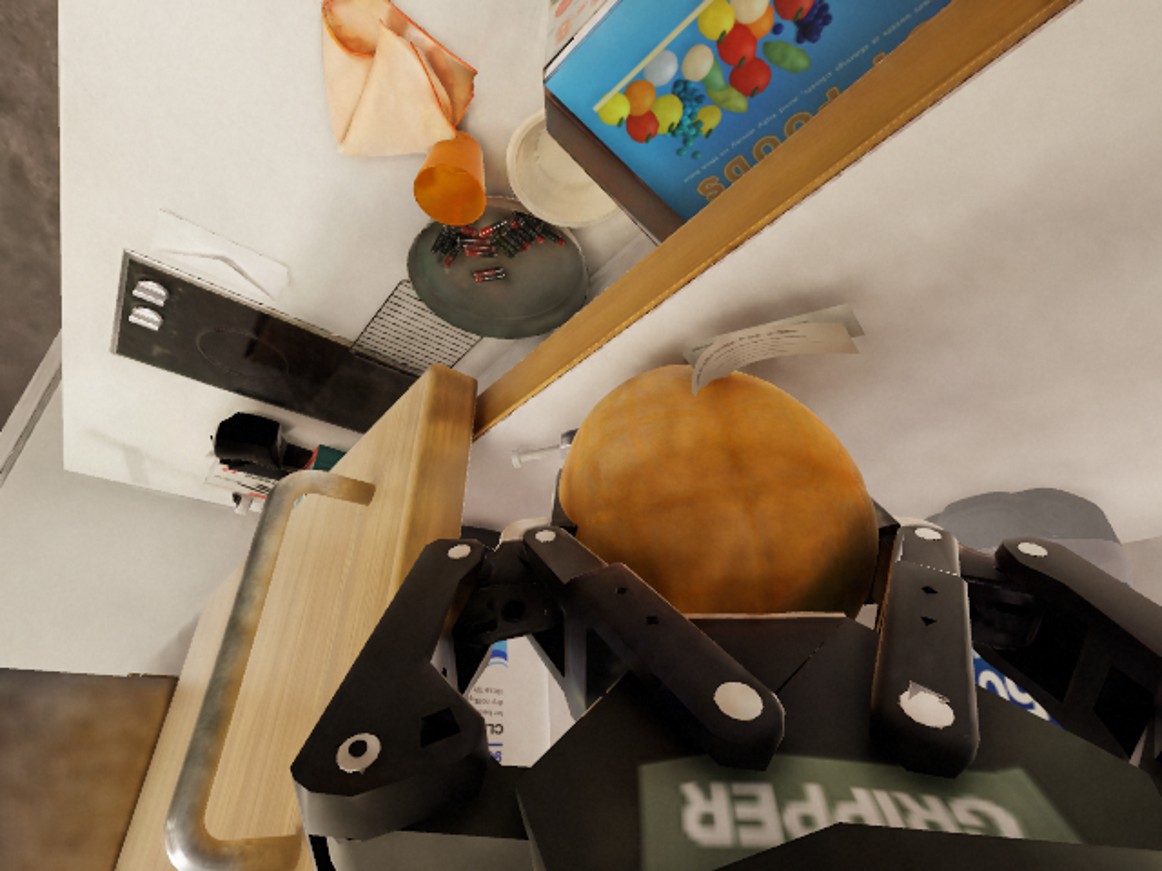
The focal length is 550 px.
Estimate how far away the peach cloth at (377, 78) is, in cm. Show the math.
Actual span ≈ 15.6 cm
Edges: (323, 78), (473, 78)
Span in pixels = 473 - 323 = 150 px
Depth = focal length × actual span / span in pixels = 550 × 15.6 / 150 = 57.2 cm
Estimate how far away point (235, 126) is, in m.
0.626
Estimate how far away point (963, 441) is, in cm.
19.5
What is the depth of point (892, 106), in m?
0.098
